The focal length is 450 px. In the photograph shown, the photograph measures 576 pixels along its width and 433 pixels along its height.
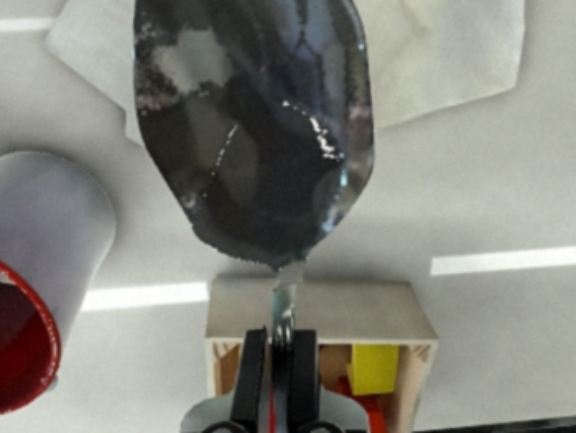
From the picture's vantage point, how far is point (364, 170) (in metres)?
0.105

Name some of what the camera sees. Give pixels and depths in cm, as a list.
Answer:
- metal spoon [252, 69]: 10.1 cm

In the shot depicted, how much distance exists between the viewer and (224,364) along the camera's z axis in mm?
317

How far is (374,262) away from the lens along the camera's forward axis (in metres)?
0.295

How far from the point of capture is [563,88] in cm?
25.6

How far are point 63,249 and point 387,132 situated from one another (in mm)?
177

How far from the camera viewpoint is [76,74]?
24.2 cm

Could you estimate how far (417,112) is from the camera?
0.793 feet

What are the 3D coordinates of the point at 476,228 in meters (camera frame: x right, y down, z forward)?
(0.124, 0.010, 0.288)

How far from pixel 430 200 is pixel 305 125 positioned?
0.627ft

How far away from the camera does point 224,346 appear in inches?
9.42

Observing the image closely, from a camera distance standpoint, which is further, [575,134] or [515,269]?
[515,269]

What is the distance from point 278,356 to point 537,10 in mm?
226

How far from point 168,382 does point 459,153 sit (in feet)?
0.842

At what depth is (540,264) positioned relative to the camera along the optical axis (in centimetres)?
30.2

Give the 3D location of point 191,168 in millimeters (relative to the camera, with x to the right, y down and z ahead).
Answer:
(-22, -10, 109)
